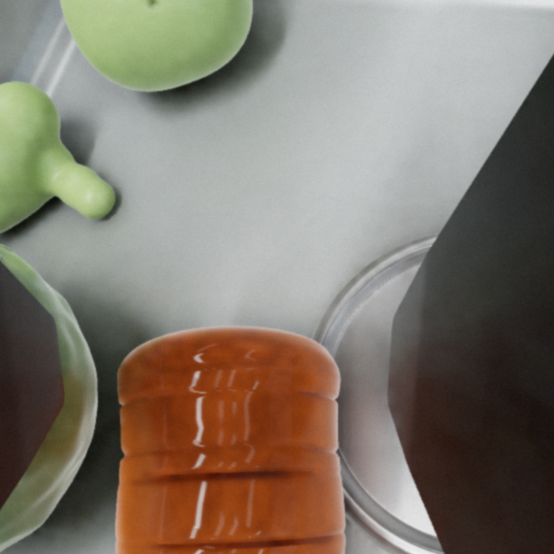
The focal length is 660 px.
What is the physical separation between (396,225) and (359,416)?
0.033 metres

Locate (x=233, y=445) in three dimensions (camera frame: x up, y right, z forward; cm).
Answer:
(-1.9, -0.5, 7.7)

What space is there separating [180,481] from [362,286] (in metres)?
0.046

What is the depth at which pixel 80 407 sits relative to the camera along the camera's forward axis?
0.301 ft

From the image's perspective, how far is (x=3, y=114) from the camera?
0.414 ft

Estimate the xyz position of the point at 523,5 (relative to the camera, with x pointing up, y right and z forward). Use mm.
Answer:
(48, 44, 118)

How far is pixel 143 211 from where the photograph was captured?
131 millimetres

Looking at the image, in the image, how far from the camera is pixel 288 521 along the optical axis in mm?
75

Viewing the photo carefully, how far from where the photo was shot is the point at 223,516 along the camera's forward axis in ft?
0.242

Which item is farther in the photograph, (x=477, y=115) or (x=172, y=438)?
(x=477, y=115)

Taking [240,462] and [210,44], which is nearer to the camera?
[240,462]

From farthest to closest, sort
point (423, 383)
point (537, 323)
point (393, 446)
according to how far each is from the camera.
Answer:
point (393, 446)
point (423, 383)
point (537, 323)

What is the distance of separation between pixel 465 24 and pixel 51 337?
0.092m

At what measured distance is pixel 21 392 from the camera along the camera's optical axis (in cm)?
6.8

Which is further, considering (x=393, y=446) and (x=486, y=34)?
(x=486, y=34)

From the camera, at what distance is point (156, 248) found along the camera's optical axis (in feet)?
0.417

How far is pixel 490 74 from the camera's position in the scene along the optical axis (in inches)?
4.57

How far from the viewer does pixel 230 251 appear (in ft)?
0.397

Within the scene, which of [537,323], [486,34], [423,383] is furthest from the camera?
[486,34]

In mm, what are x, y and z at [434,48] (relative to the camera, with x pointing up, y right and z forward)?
(42, 29, 122)

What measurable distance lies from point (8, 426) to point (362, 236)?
0.067 m

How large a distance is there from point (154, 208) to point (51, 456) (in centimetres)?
5.7
